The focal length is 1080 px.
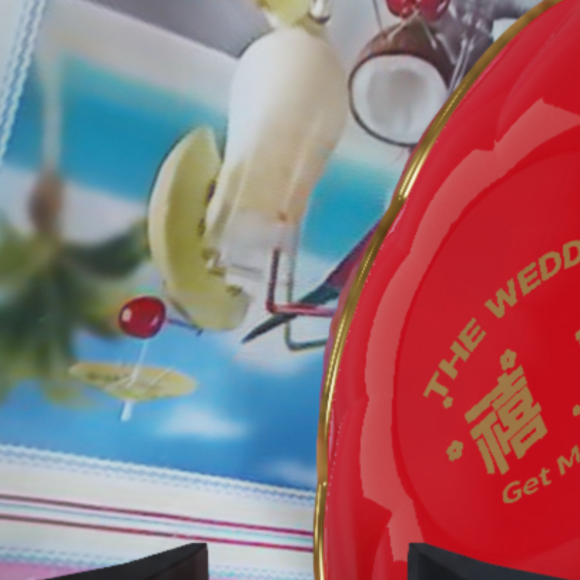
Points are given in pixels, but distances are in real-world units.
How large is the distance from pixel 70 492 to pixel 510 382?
0.113 metres

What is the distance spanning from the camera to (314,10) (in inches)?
8.68

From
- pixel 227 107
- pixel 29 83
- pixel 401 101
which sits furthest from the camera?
pixel 401 101

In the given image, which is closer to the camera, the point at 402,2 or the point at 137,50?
the point at 137,50

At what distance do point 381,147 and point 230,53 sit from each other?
0.137 feet

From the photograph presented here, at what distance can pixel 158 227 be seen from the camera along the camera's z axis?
8.34 inches

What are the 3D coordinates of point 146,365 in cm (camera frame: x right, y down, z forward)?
(-2.9, 1.5, 21.7)

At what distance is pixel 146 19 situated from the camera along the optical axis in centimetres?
20.3

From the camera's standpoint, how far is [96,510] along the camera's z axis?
217 millimetres

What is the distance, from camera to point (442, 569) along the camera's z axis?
130 mm

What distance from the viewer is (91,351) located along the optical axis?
21.0 centimetres

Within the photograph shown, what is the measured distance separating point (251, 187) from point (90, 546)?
0.080m

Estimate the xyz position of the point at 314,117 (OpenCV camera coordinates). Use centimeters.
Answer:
(0.5, -3.6, 22.5)

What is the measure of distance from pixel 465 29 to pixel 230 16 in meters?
0.058

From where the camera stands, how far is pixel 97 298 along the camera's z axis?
20.8 cm

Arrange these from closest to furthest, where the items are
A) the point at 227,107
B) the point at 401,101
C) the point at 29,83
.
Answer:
1. the point at 29,83
2. the point at 227,107
3. the point at 401,101

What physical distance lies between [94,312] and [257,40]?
0.062 meters

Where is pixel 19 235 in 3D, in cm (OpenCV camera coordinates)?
(-4.9, -1.0, 19.8)

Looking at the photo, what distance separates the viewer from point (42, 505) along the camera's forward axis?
8.30 inches

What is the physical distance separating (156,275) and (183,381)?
0.077 feet

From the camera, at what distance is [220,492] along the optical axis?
0.232m

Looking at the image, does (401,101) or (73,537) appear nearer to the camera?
(73,537)

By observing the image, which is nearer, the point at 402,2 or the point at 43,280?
the point at 43,280
